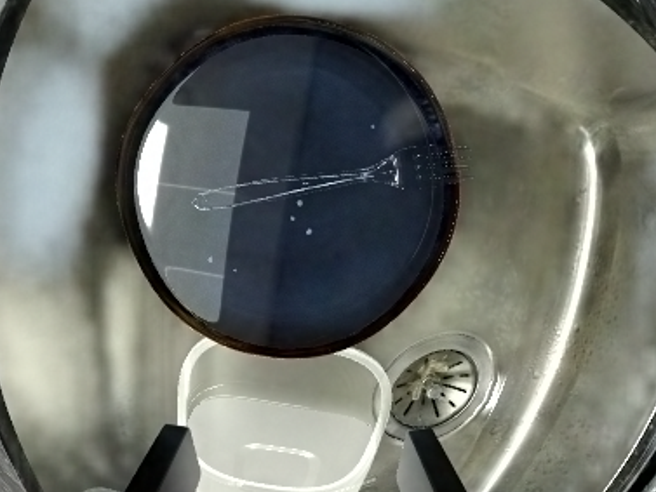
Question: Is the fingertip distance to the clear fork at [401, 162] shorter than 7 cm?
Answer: No.

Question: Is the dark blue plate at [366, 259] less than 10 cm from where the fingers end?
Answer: No.

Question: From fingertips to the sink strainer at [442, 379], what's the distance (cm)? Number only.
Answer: 23.0

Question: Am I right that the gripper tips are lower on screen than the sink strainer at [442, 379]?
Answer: Yes.

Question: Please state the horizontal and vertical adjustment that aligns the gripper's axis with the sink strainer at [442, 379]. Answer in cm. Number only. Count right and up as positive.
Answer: (13.1, -8.7)

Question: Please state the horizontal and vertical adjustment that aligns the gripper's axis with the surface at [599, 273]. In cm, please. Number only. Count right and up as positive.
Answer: (25.9, 2.0)

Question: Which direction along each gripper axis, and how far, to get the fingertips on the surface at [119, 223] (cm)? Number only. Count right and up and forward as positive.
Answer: (-12.9, 6.1, 12.3)

